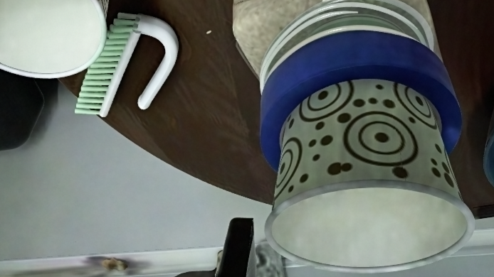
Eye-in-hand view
the cup at (390, 152) physical width - 8 cm
the blue ring/the green scrub brush farther from lens - the green scrub brush
straight-line distance the cup at (390, 152) to the blue ring at (310, 65) - 6 cm
